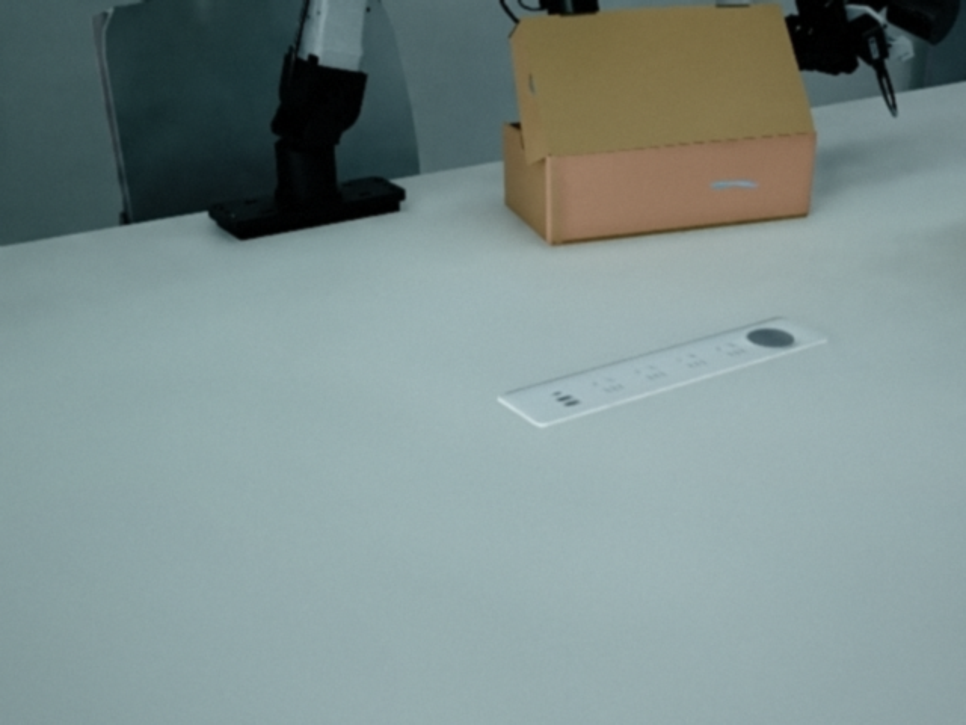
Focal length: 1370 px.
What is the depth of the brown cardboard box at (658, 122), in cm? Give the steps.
True size ≈ 32.2 cm
Edges: (502, 134), (810, 111)
Size in the image = √((810 - 502)² + (134 - 111)²) = 309 px
Depth = focal length × true size / size in the image = 1370 × 32.2 / 309 = 142.8 cm
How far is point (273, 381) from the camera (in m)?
1.07
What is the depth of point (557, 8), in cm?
149.2
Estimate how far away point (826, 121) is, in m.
1.87
